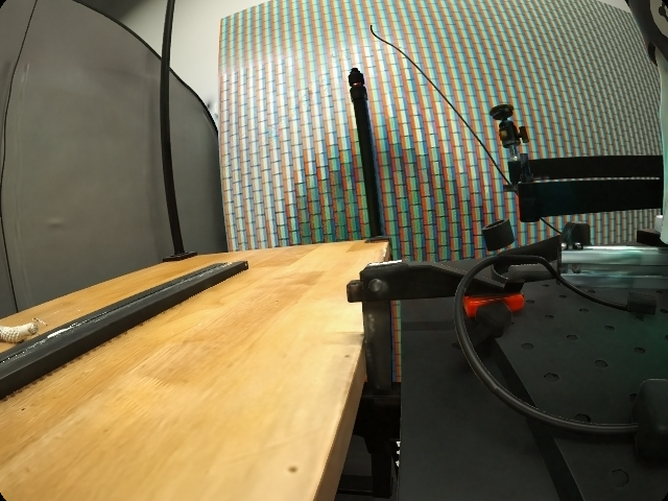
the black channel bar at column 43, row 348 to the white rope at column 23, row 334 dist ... 10.6 cm.
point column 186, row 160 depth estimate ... 92.4 cm.
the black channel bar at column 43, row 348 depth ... 13.2 cm.
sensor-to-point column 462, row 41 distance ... 73.2 cm.
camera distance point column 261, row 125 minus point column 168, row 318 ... 66.5 cm.
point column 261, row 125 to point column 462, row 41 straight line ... 78.3 cm.
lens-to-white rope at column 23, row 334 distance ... 16.3 cm.
